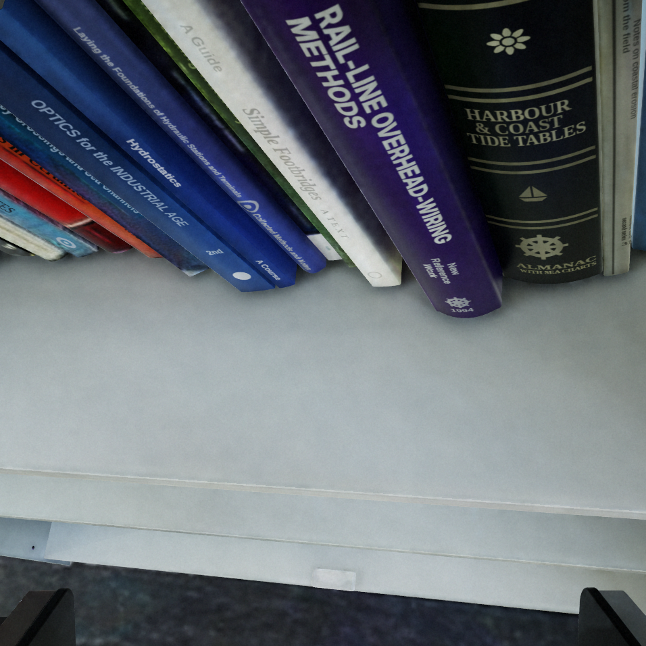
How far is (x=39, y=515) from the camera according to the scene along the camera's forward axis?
80.1cm

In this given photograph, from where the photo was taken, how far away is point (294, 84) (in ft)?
0.844

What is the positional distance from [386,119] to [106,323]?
27.2 centimetres

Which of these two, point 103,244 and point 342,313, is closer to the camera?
point 342,313

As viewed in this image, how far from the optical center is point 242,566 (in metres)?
1.122

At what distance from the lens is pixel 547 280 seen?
410 mm

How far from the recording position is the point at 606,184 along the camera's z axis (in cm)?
33.0

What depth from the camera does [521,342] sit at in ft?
1.347

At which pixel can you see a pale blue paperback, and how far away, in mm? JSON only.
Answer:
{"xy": [59, 234], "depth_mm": 466}

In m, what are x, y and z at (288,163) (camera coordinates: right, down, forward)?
(-0.015, -0.069, 0.327)

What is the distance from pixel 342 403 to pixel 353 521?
341mm

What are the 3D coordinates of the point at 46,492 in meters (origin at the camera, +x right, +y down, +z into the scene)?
(-0.294, 0.181, 0.809)

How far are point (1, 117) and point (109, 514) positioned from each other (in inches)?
21.25

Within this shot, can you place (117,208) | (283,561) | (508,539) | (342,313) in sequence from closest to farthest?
(117,208), (342,313), (508,539), (283,561)

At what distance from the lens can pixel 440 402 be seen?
40.8cm

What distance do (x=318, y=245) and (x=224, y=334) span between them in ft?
0.256

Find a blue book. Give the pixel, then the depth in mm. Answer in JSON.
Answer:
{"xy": [73, 7], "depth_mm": 264}

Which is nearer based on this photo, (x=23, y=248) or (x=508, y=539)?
(x=23, y=248)

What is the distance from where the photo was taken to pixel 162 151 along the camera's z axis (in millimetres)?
334
